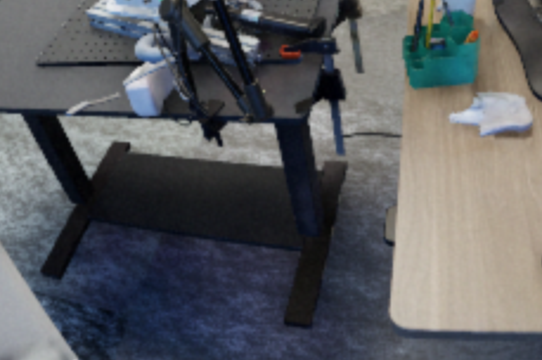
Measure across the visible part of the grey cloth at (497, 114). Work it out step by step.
Physical size ≈ 13.5 cm
Edges: (450, 114), (531, 114)
Size in pixels = 531 − 450 = 81 px
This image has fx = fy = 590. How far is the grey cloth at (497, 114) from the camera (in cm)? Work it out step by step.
Distance = focal length × physical size / size in pixels = 590 × 13.5 / 81 = 98.3 cm
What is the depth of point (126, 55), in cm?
115.8
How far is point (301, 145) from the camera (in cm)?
141.4
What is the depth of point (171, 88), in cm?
107.1
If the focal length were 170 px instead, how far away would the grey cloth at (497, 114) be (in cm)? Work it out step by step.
Distance = focal length × physical size / size in pixels = 170 × 13.5 / 81 = 28.3 cm
